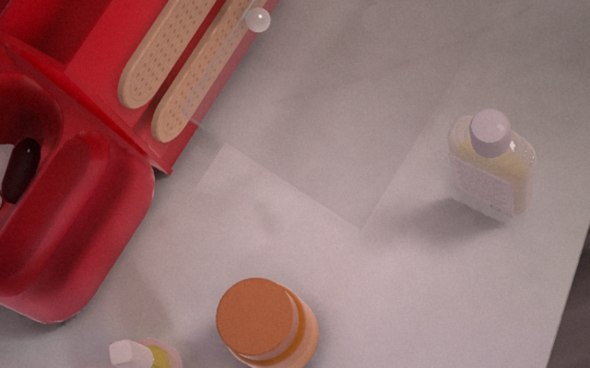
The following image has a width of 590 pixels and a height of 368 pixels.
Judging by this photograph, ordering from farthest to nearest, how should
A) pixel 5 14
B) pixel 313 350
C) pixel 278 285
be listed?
pixel 313 350 > pixel 278 285 > pixel 5 14

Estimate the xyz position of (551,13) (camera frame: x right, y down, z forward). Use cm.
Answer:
(16.8, -11.2, 68.1)

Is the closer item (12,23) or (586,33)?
(12,23)

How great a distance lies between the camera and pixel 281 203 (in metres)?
0.680

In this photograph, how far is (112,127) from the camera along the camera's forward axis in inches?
24.94

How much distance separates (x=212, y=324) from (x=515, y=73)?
0.255m

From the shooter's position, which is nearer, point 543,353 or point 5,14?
point 5,14

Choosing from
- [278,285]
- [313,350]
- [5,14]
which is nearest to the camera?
[5,14]

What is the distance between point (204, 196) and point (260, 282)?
0.386 ft

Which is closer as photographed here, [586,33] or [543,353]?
[543,353]

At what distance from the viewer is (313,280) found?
2.165ft

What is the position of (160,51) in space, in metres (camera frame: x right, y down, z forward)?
(-0.078, -0.077, 0.602)

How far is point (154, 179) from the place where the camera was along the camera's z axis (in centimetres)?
69.1

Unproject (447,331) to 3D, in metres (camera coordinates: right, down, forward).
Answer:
(0.093, 0.090, 0.633)

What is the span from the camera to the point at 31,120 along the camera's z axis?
0.718 metres

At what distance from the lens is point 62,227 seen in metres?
0.661

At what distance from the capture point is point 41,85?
0.581 metres

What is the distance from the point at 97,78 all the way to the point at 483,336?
0.275 meters

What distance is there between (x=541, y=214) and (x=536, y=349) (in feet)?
0.274

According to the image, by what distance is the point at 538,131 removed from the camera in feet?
2.164

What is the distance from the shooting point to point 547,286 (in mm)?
629

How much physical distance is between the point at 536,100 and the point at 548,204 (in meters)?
0.070

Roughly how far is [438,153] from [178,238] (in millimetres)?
179
